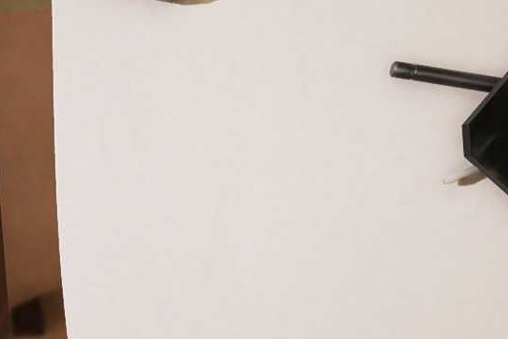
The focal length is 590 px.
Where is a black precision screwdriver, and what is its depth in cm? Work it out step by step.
Location: (427, 73)
Endpoints: (390, 68), (495, 85)
Size in the image = sqrt((495 - 390)^2 + (85 - 68)^2) = 106 px
Real size ≈ 6.5 cm
Depth = focal length * real size / size in the image = 590 * 6.5 / 106 = 36.2 cm
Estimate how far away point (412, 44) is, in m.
0.375
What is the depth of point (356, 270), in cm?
38.6
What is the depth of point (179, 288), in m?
0.393
